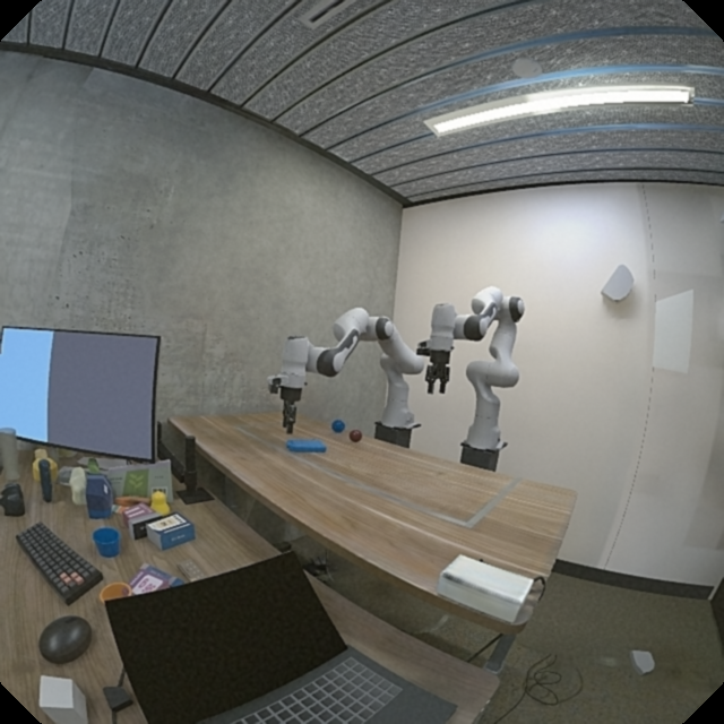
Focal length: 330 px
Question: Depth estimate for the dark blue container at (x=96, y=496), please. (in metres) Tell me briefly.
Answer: Approximately 0.62 m.

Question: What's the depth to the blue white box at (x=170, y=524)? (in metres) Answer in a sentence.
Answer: I'd estimate 0.65 m.

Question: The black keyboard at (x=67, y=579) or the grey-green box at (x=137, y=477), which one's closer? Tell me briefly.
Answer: The black keyboard, I think.

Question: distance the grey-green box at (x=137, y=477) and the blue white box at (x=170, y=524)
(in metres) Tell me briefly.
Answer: 0.23 m or so.

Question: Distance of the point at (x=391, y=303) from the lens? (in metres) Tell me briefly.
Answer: Depth: 2.47 m.

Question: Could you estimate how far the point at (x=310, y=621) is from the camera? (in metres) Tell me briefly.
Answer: 0.40 m from the camera.

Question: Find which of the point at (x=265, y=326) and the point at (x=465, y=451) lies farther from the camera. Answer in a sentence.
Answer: The point at (x=265, y=326), it's more distant.

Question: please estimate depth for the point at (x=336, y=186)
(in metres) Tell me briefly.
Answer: Depth: 1.94 m.

